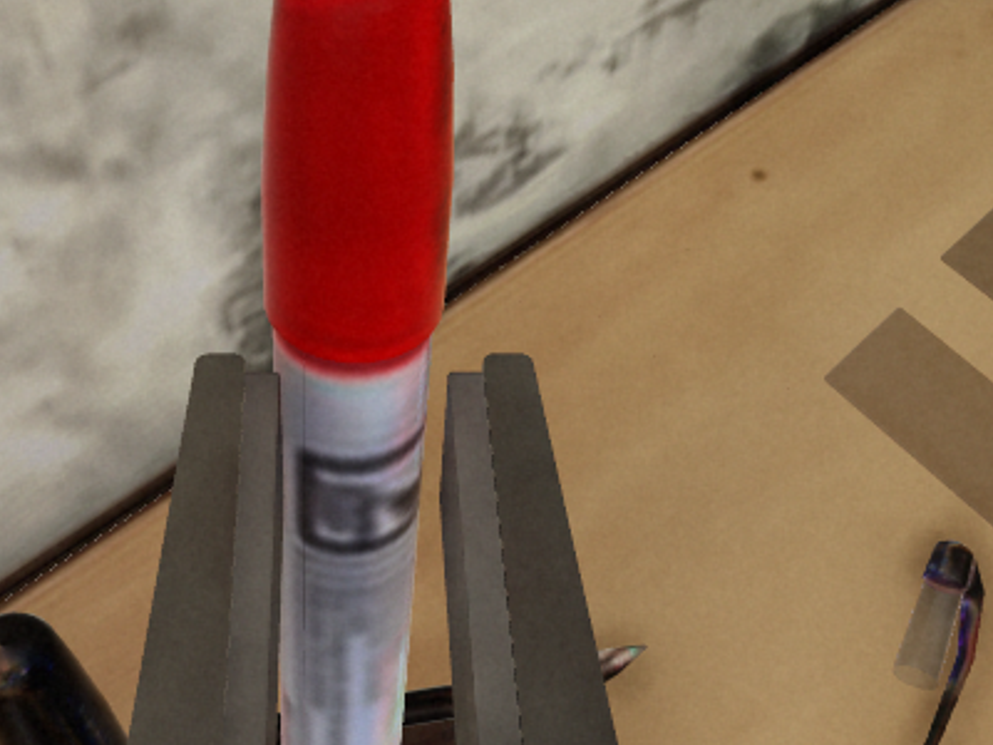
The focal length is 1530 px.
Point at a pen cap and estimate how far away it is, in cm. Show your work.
Pixel: (912, 661)
Edges: (904, 637), (975, 660)
Apparent size = √((975 - 904)² + (660 - 637)²) = 75 px
True size ≈ 1.5 cm
Distance from the camera = focal length · true size / apparent size = 1530 · 1.5 / 75 = 30.6 cm
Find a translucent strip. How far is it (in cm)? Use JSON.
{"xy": [952, 420], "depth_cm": 35.1}
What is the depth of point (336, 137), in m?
0.115
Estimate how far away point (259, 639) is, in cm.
11.2
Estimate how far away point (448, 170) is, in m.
0.123
